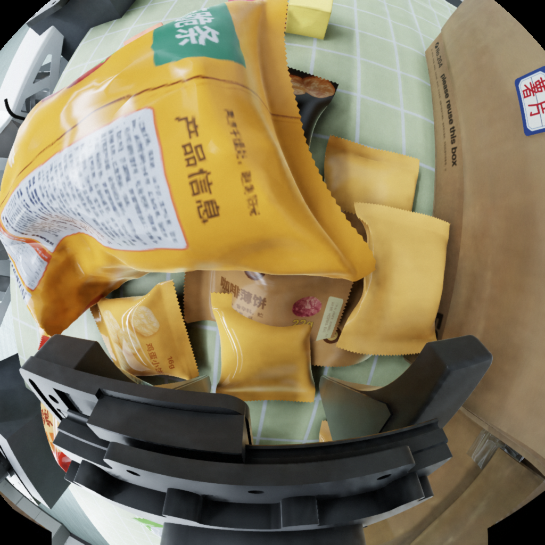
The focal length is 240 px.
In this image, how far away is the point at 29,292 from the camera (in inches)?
3.59

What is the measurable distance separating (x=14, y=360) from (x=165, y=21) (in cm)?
47.4

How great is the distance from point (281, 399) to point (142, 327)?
0.106m

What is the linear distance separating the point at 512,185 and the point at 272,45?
0.447ft

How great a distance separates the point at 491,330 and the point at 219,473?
12.9 cm

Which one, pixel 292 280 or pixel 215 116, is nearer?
pixel 215 116

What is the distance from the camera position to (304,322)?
0.140 metres

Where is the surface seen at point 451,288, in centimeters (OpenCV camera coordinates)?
(11.2, 1.0, 12.3)

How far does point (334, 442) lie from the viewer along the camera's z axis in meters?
0.035

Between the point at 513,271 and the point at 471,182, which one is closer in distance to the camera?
the point at 513,271

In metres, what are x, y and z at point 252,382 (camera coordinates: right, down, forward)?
(-0.013, 0.069, 0.140)

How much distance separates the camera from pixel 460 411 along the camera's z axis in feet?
0.380

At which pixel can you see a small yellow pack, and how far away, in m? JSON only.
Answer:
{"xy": [249, 364], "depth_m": 0.136}

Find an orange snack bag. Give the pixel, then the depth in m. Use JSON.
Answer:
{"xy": [215, 114], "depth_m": 0.053}

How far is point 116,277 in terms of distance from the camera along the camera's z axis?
0.414ft

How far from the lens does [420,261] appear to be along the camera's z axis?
4.71 inches

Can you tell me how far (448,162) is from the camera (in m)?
0.131

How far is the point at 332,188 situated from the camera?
14.3 centimetres

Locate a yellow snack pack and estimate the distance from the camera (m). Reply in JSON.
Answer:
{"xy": [147, 346], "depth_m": 0.136}

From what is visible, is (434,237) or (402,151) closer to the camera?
(434,237)
